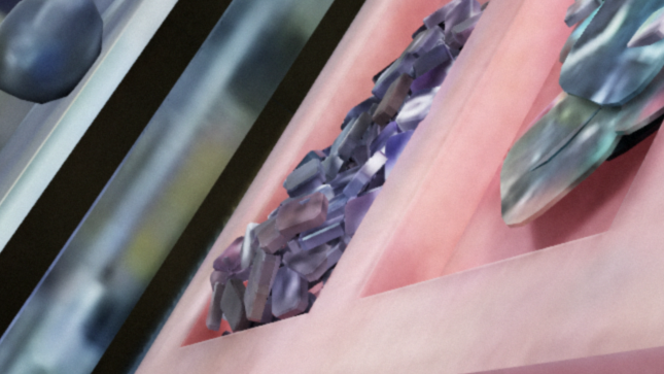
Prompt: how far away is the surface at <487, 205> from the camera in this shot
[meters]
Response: 0.303m

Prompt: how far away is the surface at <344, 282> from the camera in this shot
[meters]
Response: 0.303m

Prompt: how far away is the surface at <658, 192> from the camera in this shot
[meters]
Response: 0.209m

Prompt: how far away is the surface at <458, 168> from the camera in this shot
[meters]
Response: 0.308m

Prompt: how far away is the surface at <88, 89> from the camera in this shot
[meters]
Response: 1.886m

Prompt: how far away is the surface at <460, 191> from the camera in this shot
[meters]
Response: 0.307m

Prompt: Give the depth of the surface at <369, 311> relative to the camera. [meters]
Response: 0.279m

